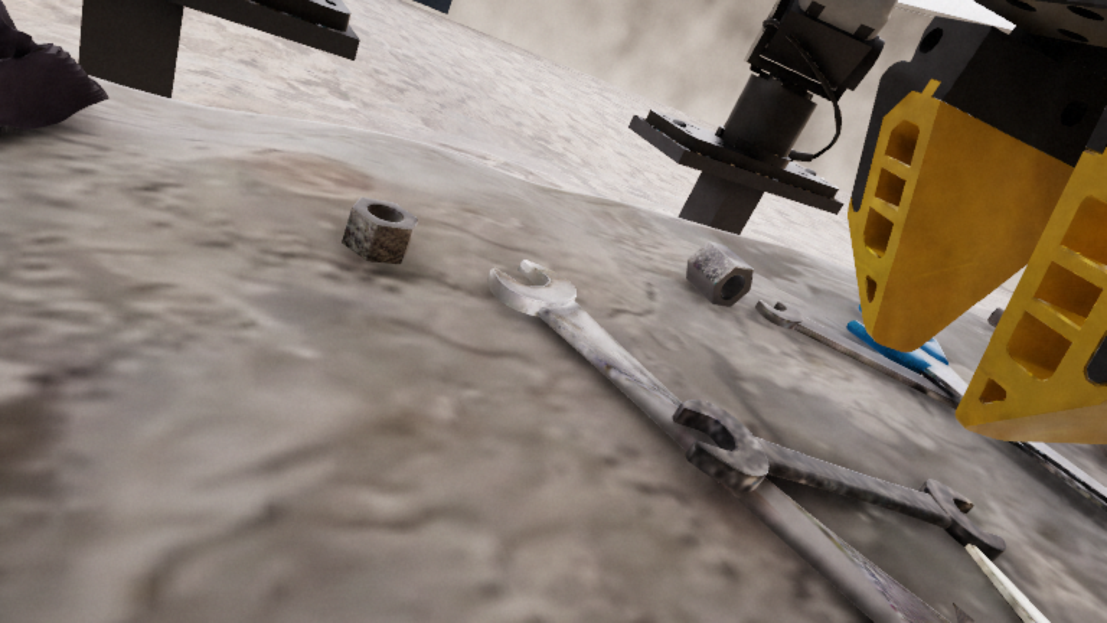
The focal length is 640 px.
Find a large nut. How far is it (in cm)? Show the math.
Pixel: (719, 268)
Edge pixels: (697, 251), (742, 296)
Apparent size = √((742 - 697)² + (296 - 251)²) = 64 px
Actual size ≈ 2.7 cm
Distance from the camera = focal length × actual size / apparent size = 640 × 2.7 / 64 = 27.0 cm
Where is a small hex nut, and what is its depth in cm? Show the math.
Pixel: (389, 234)
Edge pixels: (347, 220), (410, 241)
Apparent size = √((410 - 347)² + (241 - 220)²) = 66 px
Actual size ≈ 1.8 cm
Distance from the camera = focal length × actual size / apparent size = 640 × 1.8 / 66 = 17.5 cm
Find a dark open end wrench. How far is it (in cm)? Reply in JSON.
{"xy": [740, 467], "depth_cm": 14.5}
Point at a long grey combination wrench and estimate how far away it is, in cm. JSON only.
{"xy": [555, 302], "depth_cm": 19.0}
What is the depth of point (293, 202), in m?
0.188
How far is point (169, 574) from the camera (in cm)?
8.9
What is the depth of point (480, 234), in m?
0.224
